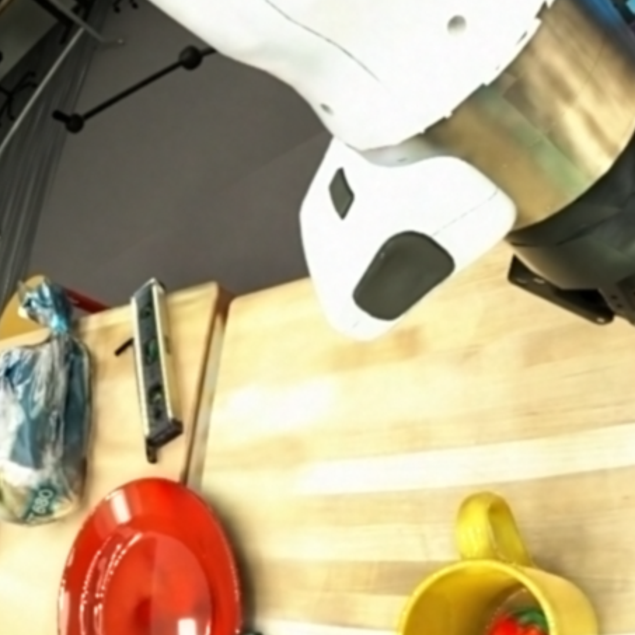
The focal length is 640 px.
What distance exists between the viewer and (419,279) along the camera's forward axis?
0.600 ft

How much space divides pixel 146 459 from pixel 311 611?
263mm

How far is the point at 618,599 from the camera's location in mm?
326

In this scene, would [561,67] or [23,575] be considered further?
[23,575]

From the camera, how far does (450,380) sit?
463 millimetres

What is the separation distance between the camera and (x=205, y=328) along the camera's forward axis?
0.662 meters

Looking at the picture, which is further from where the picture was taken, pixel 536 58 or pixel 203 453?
pixel 203 453

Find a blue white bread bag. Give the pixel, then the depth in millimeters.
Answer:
[45,419], 680 millimeters

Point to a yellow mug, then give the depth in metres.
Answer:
(459,611), 0.343 metres

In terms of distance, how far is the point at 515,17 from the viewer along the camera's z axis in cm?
12.6

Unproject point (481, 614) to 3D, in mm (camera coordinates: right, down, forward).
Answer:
(100, 188, 363)

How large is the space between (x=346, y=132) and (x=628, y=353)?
0.307 meters

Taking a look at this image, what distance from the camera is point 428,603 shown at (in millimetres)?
317

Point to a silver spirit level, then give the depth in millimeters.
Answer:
[150,339], 689 millimeters

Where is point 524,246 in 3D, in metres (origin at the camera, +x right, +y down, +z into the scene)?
(0.067, -0.023, 0.196)

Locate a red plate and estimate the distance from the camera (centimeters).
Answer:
(145, 564), 56.9 centimeters

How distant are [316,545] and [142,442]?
258 mm

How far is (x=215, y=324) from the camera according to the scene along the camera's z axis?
0.671 meters

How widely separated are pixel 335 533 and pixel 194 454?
0.661ft

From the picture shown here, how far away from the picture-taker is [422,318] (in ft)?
1.645

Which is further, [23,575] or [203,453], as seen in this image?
[23,575]
